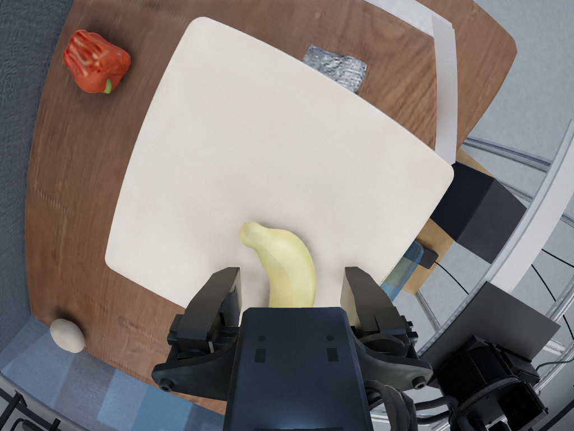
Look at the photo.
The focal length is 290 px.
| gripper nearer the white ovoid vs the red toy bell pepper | the red toy bell pepper |
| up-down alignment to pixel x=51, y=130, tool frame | 84 millimetres up |
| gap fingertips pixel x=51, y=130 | 279 millimetres |
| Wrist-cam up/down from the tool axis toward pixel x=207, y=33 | up |
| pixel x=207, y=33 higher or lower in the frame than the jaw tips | higher |
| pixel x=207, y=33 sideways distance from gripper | 38 millimetres left |
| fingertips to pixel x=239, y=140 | 76 millimetres |
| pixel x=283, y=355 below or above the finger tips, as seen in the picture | below |
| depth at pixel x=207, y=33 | 110 millimetres |
